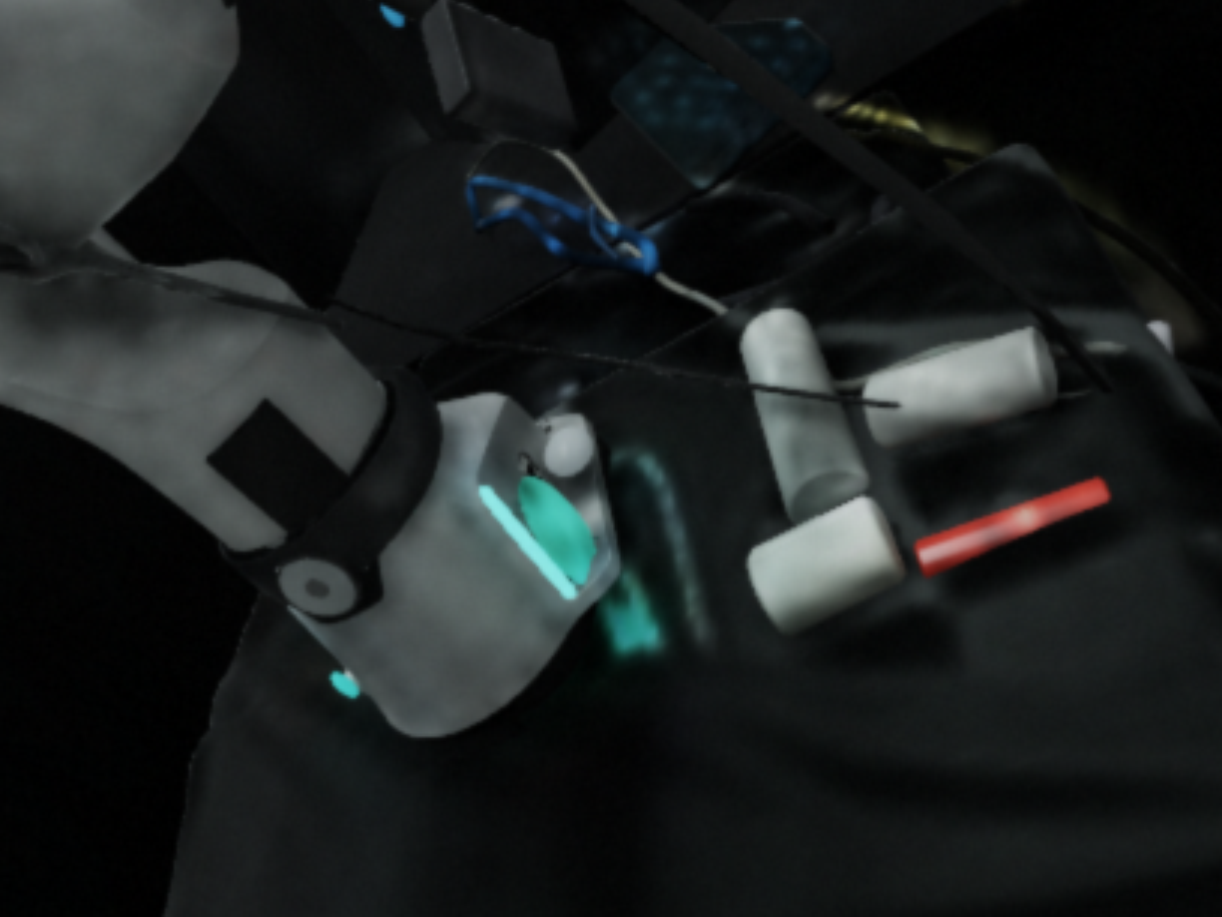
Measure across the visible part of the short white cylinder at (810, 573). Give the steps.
Real size: about 5.9 cm
Endpoints: (759, 599), (892, 532)
Apparent size = sqrt((892 - 759)^2 + (599 - 532)^2) = 149 px
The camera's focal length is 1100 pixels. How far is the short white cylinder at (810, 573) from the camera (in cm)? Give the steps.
Distance from the camera = focal length * real size / apparent size = 1100 * 5.9 / 149 = 43.6 cm
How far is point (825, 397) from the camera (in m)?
0.48
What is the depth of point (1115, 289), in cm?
47.7
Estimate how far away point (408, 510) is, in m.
0.51
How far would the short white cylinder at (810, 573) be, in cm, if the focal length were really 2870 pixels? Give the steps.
Distance from the camera = focal length * real size / apparent size = 2870 * 5.9 / 149 = 113.6 cm
